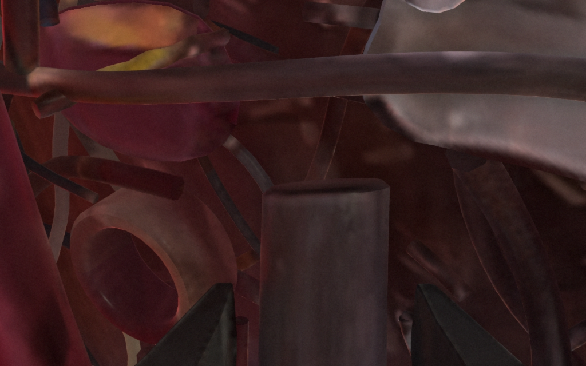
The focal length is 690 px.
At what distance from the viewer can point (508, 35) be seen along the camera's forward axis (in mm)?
81

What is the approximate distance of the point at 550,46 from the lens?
0.257 feet

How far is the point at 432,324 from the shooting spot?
0.097 m

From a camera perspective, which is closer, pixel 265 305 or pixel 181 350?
pixel 181 350

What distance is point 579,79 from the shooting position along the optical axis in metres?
0.065

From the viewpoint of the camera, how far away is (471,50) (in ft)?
0.278

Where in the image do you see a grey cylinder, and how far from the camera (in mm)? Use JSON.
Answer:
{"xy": [325, 279], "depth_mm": 103}

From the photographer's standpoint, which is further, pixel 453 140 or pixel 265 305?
pixel 265 305

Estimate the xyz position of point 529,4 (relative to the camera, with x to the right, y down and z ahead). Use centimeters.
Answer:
(2.7, -2.0, 7.9)

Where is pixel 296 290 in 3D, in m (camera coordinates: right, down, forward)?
(0.000, 0.016, 0.104)

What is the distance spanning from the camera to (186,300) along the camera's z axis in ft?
0.434

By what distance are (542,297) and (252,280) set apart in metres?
0.062

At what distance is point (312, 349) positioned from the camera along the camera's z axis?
0.103 meters

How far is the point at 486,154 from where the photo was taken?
0.276ft

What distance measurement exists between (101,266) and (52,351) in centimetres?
6.1

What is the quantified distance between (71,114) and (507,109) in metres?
0.080

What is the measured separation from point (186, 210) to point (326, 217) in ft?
0.133

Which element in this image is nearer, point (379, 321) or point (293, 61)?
point (293, 61)
